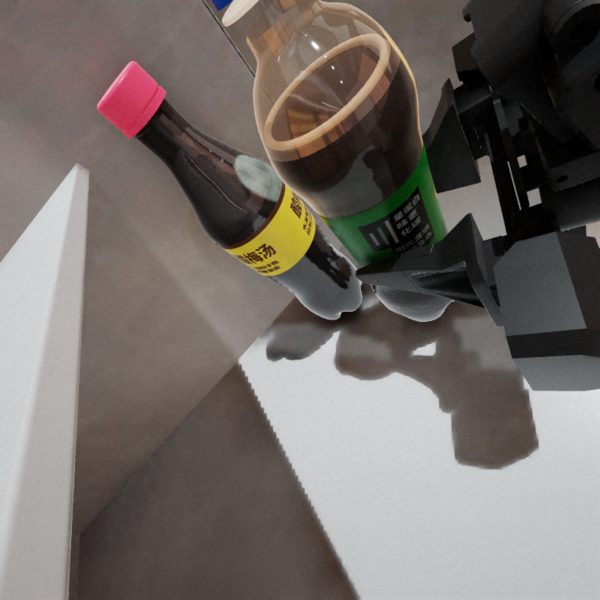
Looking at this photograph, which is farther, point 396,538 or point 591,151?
point 396,538

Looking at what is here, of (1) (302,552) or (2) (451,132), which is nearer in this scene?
(2) (451,132)

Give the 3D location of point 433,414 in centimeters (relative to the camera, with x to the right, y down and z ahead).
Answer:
(10.1, 8.7, 21.8)

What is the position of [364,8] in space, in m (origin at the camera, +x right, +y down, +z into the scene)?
(0.045, -0.204, 0.200)

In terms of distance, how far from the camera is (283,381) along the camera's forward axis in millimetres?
309

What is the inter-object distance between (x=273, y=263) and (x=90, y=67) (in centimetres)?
15.7

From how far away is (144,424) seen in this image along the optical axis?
13.57 inches

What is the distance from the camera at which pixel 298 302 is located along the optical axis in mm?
345

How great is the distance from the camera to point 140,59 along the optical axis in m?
0.18

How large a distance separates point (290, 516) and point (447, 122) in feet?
1.01

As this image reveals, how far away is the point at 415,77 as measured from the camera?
23.7 centimetres

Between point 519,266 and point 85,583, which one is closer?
point 519,266

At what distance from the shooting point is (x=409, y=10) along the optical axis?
0.664 ft

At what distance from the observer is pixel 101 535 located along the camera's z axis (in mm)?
368

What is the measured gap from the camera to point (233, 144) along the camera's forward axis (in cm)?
22.9

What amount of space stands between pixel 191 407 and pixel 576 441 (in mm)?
368

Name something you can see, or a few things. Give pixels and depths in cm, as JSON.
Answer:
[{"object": "small cola bottle", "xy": [267, 225], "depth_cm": 18.1}]

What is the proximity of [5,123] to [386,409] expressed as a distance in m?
0.32
